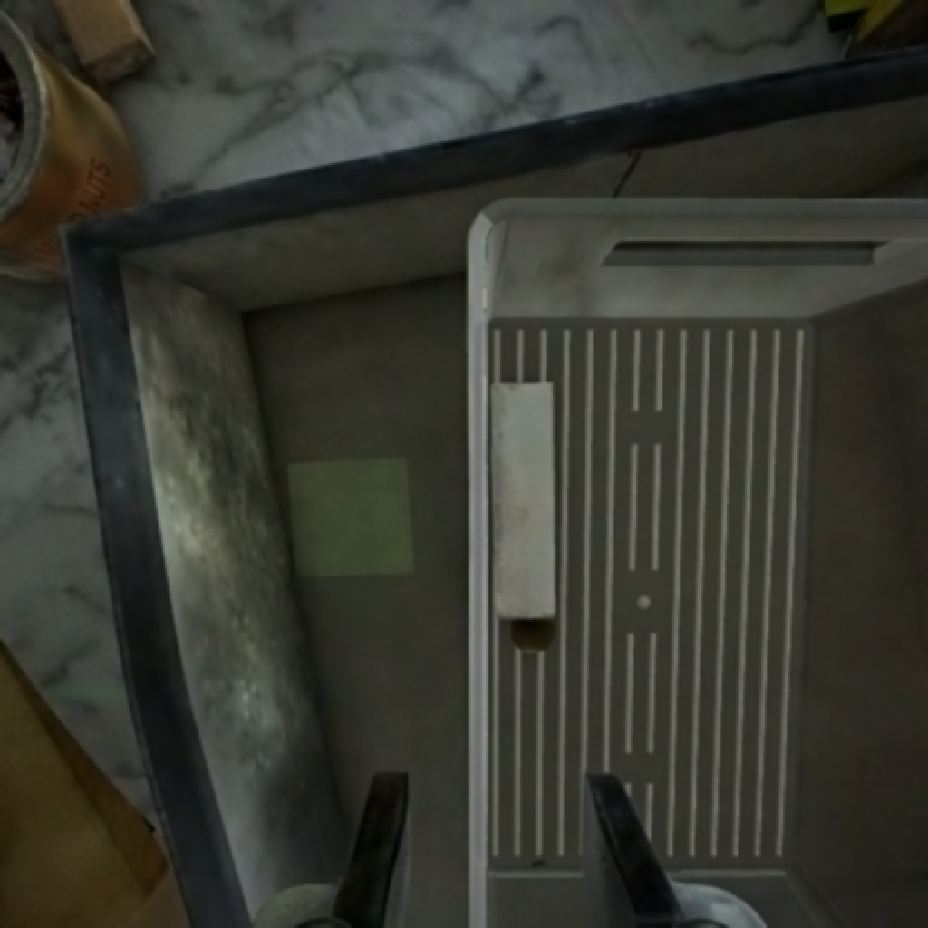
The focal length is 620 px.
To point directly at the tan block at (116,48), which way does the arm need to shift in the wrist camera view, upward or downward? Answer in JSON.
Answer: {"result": "up"}
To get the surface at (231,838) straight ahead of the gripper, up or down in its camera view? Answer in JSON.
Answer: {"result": "down"}
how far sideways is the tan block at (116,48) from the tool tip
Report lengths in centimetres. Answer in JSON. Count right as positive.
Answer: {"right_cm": -14.0}
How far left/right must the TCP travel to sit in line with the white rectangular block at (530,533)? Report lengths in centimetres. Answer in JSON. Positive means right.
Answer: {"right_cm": 2.0}
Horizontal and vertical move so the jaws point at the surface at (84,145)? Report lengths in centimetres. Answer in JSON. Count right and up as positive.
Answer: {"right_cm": -14.0, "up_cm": 17.3}
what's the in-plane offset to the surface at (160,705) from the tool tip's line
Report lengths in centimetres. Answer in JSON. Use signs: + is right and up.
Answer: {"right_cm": -8.6, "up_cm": 0.2}
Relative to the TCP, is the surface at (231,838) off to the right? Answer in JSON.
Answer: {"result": false}
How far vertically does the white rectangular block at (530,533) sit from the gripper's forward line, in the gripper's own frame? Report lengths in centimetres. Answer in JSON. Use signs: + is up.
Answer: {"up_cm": 3.1}
